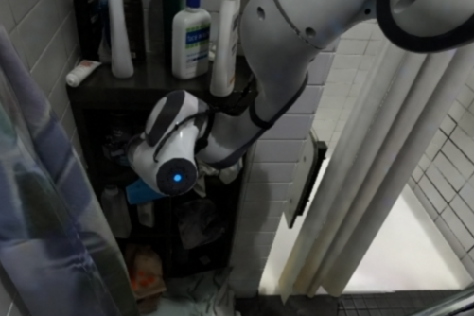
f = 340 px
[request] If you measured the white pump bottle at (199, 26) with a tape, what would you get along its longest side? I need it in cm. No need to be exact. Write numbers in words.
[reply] Fourteen centimetres.
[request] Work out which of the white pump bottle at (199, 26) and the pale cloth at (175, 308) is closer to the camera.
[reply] The white pump bottle.
